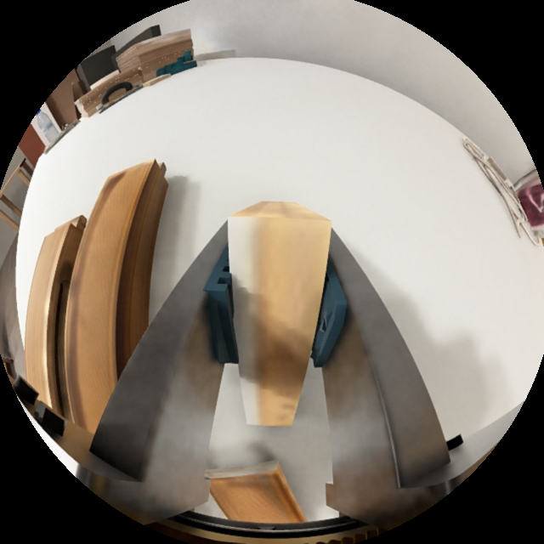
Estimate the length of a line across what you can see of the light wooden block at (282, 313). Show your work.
True size ≈ 1.8 cm
Endpoints: (233, 313), (318, 313)
Size in the image = 318 − 233 = 85 px
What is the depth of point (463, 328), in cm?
8.7
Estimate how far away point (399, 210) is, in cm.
12.1
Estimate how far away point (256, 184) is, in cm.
12.6
